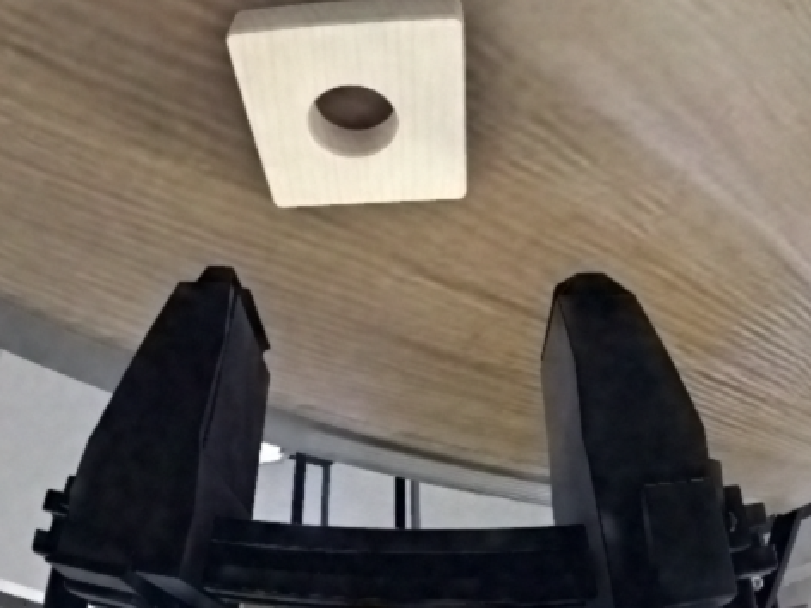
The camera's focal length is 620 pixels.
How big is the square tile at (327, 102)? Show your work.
Physical span ~ 4.2 cm
Endpoints: (244, 107), (465, 96)
Span in pixels = sqrt((465 - 244)**2 + (107 - 96)**2) = 221 px
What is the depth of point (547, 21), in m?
0.113
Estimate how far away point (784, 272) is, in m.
0.177
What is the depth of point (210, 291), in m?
0.086
